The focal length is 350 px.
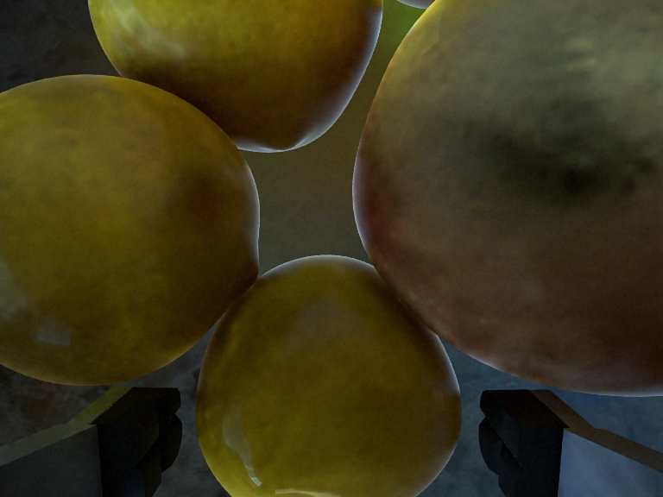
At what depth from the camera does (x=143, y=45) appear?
6.6 cm

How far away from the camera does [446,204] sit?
0.051 m

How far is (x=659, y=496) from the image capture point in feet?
0.179

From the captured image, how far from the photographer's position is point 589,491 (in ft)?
0.208

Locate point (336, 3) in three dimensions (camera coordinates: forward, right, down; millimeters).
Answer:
(66, 1, -46)

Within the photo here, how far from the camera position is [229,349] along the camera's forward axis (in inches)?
2.68

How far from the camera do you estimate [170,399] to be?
80 mm

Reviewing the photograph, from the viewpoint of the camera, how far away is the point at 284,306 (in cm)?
6.7

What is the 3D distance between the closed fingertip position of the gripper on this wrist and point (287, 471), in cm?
3.1

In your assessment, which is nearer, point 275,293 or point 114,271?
point 114,271

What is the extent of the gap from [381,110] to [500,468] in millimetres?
77

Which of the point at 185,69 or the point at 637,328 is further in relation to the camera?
the point at 185,69

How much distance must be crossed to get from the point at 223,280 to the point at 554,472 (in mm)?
74

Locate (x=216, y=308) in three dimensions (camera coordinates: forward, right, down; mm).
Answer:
(69, -23, 12)

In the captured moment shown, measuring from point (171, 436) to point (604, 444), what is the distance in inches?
3.44

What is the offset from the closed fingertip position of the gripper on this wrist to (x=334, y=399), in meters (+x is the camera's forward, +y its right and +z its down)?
(-0.029, 0.001, -0.015)

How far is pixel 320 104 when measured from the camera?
8.0 centimetres

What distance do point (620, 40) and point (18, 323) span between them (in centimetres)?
8.2

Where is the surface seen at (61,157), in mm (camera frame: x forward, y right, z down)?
(48, -36, -12)

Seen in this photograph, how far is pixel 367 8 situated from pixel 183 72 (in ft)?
0.128

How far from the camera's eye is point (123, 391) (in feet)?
0.262

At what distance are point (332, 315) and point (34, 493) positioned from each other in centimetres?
5.8

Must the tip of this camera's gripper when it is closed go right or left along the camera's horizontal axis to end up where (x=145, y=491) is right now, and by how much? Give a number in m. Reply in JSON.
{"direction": "left", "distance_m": 0.036}
